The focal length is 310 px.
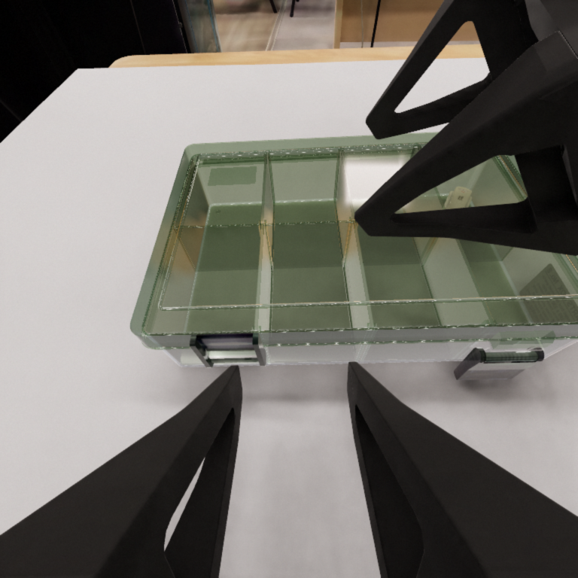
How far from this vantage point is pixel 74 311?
0.609 ft

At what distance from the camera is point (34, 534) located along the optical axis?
43 millimetres

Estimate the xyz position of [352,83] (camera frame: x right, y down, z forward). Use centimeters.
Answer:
(6.9, -22.4, 33.4)

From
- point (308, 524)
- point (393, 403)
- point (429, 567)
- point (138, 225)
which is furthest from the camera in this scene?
point (138, 225)

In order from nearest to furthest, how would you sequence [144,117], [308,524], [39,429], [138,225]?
[308,524] < [39,429] < [138,225] < [144,117]

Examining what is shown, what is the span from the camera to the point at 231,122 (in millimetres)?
300

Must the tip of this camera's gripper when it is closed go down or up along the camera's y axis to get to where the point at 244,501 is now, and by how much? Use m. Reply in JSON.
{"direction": "down", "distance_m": 0.057}

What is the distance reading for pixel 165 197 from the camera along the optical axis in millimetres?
241

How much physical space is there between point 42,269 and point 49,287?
0.019m

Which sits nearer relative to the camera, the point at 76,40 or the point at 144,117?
the point at 144,117

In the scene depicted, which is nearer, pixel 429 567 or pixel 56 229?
pixel 429 567

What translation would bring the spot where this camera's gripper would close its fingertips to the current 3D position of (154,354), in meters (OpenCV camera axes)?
(-0.075, 0.003, 0.054)

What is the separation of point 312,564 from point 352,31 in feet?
5.494

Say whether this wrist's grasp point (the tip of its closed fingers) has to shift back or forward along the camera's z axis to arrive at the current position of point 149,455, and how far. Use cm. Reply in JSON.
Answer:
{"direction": "back", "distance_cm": 5.4}

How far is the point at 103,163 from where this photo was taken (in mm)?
271

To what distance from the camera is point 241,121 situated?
300 millimetres

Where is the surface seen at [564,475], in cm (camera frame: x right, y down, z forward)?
(11.5, 7.8, 12.8)

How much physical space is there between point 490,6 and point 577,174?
0.103 m

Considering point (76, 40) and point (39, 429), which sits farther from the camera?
point (76, 40)

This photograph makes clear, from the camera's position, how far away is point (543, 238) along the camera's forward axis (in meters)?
0.104

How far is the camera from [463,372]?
0.465 feet

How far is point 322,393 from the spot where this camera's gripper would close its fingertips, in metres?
0.046

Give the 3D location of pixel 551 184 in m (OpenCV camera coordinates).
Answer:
(0.080, -0.032, 0.094)

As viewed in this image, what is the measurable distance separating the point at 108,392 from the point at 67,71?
1.376 meters

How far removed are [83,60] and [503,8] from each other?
1.515 meters

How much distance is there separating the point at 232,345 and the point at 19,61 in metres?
1.653

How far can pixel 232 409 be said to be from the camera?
3.94 inches
